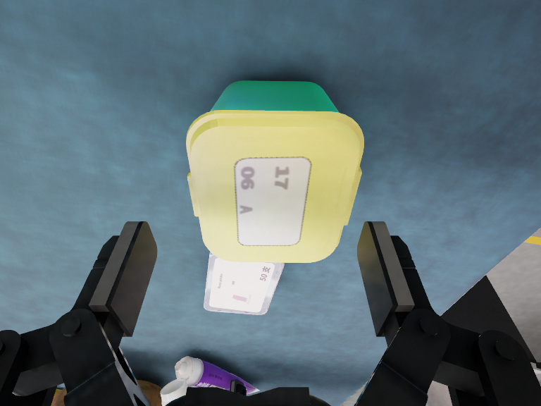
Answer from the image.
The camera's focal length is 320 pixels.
How far to the side of the end effector does the surface at (246, 176) lie in centimetres?

left by 0.5

What's the left-right separation from the fingertips to the surface at (358, 70) in centimetres?

right by 5.4

In the left-right direction, how far is the surface at (509, 160) from the fingers in centimetres?

right by 16.6

Would the hand remain short of the surface at (358, 70) following a 10cm forward move along its axis?

no

